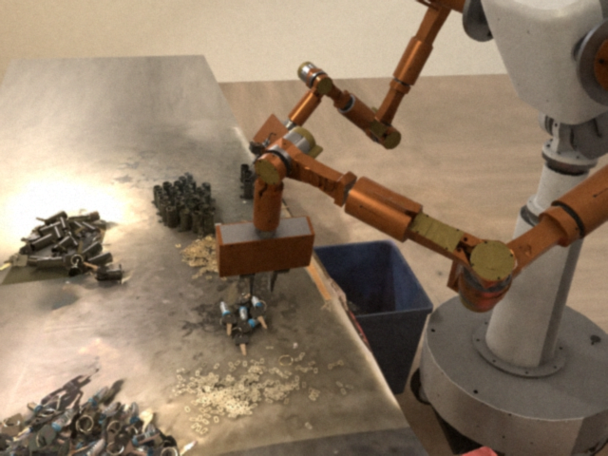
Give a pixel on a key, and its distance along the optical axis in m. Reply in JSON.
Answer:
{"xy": [228, 321], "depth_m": 1.095}

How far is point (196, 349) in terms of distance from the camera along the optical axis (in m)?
1.053

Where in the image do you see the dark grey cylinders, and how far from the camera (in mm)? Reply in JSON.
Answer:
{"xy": [35, 260], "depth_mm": 1217}

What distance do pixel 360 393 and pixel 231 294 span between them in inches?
13.21

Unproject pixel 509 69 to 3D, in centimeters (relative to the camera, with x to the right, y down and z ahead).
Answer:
(45.5, -35.0, 137.6)

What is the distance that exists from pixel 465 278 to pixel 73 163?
1184mm

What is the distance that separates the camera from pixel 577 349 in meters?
1.748

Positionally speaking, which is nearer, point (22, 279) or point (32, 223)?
point (22, 279)

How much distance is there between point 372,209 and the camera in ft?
2.781

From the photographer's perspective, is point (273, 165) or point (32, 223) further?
point (32, 223)

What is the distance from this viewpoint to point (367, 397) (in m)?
0.969

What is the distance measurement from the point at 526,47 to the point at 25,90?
1.670 metres

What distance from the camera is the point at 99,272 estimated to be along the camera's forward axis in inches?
46.78

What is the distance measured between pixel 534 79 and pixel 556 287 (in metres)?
0.544

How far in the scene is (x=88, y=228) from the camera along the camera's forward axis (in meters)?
1.337

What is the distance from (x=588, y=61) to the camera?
107.2 centimetres

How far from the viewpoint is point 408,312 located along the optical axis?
182.4 cm

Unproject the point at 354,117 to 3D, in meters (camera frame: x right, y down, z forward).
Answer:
(0.131, -0.284, 1.597)

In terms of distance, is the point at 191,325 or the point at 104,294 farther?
the point at 104,294
